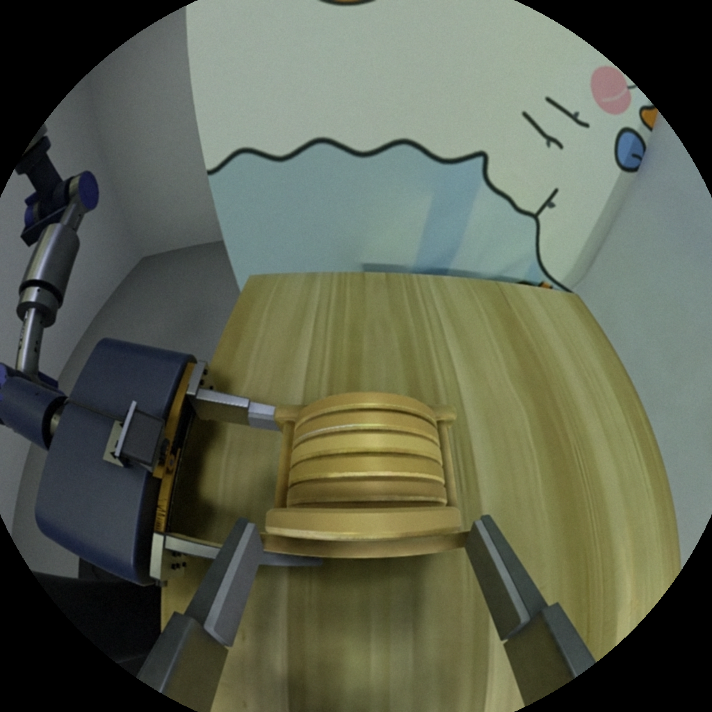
I want to know how far the wooden coaster near (357, 399) is from the camera.

Estimated at 11.2 centimetres.

What distance is there between the wooden coaster near (357, 399) and the spot at pixel (441, 547)?

7.7 centimetres or so.

how much behind the spot at pixel (92, 472) is the spot at pixel (538, 301)

The spot at pixel (538, 301) is farther by 22.9 centimetres.

How far is the spot at pixel (538, 301) from the spot at pixel (427, 316)?

Roughly 18.6 centimetres in a straight line.

What distance is the spot at pixel (441, 547) from the camera at?

Maybe 9.2 centimetres.

